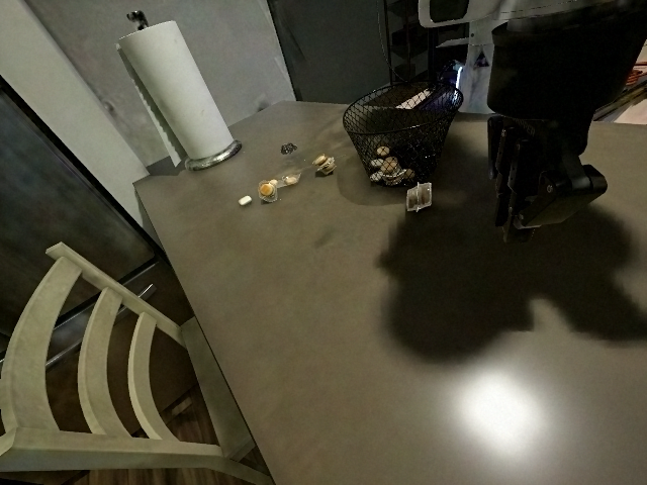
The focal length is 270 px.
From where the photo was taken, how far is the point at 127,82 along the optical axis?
1.22 metres

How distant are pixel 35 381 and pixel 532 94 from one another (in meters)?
0.60

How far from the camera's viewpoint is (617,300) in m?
0.23

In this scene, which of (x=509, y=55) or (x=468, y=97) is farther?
(x=468, y=97)

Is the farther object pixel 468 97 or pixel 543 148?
pixel 468 97

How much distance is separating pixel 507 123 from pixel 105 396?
63.9 centimetres

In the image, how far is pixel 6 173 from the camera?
0.62 meters

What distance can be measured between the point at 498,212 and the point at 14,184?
3.234 feet

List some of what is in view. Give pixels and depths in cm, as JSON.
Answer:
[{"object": "silver paper towel holder", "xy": [212, 162], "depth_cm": 72.5}, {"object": "black wire mesh bowl", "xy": [406, 146], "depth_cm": 51.8}, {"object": "white paper towel roll", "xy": [155, 62], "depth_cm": 58.8}, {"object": "clear plastic package", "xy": [416, 196], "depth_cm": 35.6}, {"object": "wooden chair", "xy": [19, 382], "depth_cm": 32.3}]

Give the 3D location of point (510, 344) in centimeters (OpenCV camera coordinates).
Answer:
(15.7, 8.6, 22.4)

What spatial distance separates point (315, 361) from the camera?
0.26 metres

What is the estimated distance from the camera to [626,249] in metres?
0.26

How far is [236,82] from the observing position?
1478mm

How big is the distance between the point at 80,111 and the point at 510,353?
1010mm

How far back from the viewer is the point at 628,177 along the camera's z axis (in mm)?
321

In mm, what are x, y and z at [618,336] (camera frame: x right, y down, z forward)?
(230, 74, 207)

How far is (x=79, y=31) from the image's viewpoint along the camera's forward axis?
3.521ft

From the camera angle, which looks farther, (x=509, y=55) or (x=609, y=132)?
(x=609, y=132)
